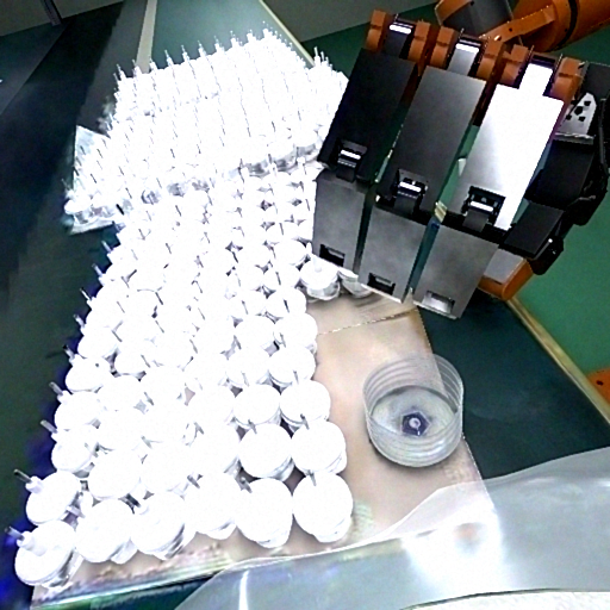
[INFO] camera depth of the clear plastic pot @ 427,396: 13 inches
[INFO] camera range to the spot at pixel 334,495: 11 inches
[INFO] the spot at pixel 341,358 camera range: 15 inches
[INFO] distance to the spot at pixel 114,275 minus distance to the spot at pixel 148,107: -14 inches
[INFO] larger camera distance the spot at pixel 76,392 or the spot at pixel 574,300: The spot at pixel 574,300
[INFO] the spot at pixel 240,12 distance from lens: 56 inches
